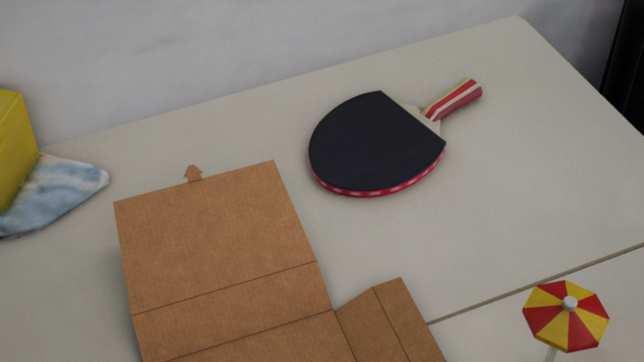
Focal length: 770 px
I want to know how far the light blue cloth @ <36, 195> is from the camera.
It's 88.0 cm away.
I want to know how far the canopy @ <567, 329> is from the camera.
It's 60.5 cm away.
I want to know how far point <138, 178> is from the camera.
It's 91.0 cm away.
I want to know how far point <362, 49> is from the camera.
It's 105.4 cm away.
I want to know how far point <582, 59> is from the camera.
It's 125.5 cm away.
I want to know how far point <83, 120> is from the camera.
It's 95.1 cm away.
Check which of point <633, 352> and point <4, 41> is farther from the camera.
Point <4, 41> sits farther back.
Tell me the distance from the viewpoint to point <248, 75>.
Estimated at 100.6 cm.
